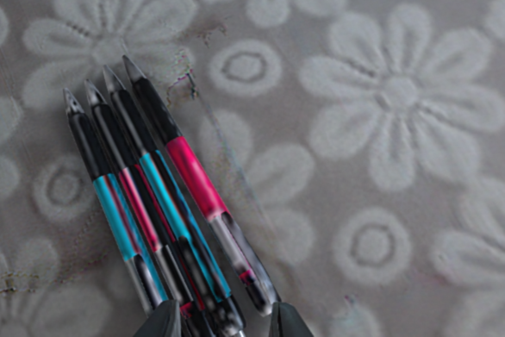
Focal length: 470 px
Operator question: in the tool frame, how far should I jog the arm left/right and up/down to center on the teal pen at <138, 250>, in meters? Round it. 0.04 m to the left, then 0.05 m down.
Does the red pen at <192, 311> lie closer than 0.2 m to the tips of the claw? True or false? True.
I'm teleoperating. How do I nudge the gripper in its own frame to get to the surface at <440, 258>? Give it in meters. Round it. 0.09 m to the right, then 0.05 m down, then 0.09 m forward.
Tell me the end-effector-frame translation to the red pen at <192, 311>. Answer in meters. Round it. 0.01 m to the left, then 0.07 m down, then 0.08 m forward.
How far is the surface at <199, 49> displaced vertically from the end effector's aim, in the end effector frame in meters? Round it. 0.02 m up.
